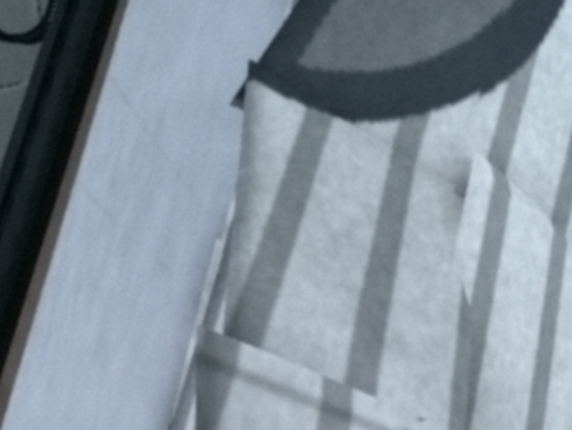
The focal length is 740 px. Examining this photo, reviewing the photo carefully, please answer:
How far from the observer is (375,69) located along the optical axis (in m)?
0.212

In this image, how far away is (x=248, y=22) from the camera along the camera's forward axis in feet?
1.091

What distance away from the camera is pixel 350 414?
0.137m

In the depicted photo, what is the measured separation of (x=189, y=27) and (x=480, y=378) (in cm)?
21.9

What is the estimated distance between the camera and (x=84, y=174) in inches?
12.59

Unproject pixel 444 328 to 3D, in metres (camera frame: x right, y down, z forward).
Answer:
(0.036, 0.027, 0.173)

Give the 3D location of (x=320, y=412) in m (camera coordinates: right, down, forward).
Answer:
(0.006, 0.036, 0.131)

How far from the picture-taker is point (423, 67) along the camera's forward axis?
216mm

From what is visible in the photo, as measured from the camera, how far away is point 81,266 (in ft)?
0.992

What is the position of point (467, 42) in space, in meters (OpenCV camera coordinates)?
(0.051, -0.048, 0.223)

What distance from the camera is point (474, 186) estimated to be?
0.663ft

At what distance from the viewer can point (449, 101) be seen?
0.707 feet

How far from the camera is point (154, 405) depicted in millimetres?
272
